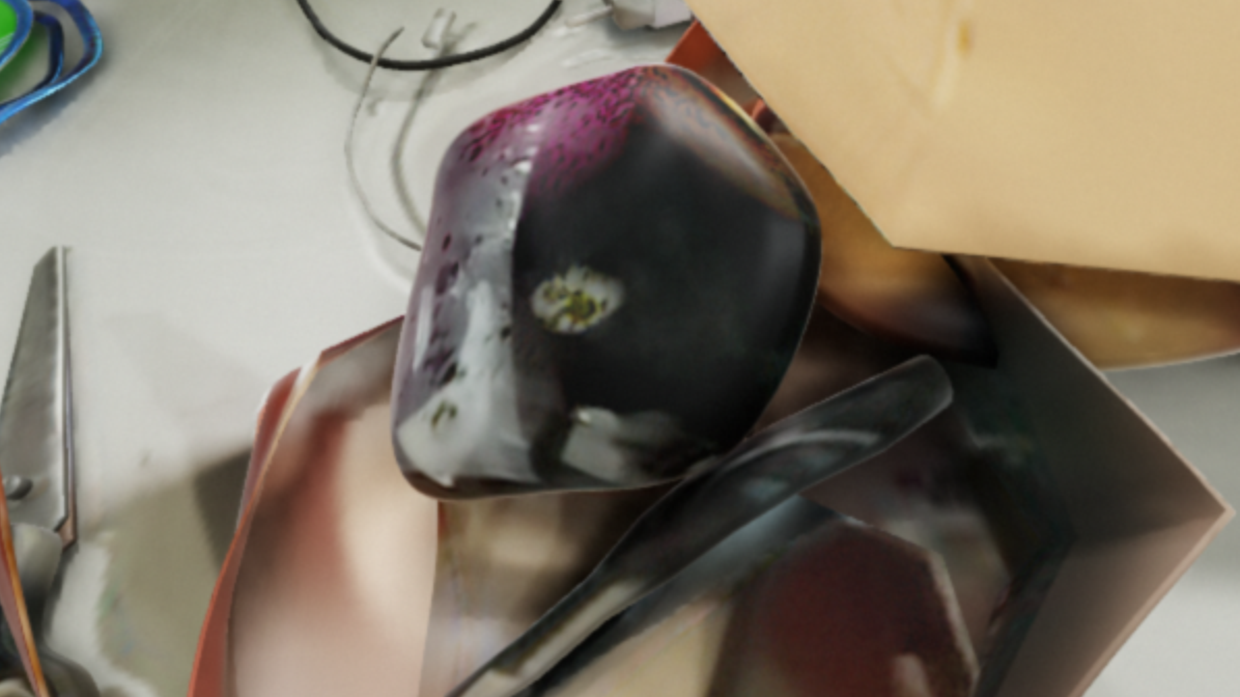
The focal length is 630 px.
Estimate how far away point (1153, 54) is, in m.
0.13
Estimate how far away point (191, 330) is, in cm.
18.5
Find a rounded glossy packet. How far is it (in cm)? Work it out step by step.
Location: (523, 337)
Endpoints: (410, 294), (820, 261)
Size in pixels = sqrt((820 - 410)^2 + (294 - 261)^2) = 411 px
Physical size ≈ 8.4 cm
Depth = focal length * physical size / size in pixels = 630 * 8.4 / 411 = 12.9 cm
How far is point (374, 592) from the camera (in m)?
0.14
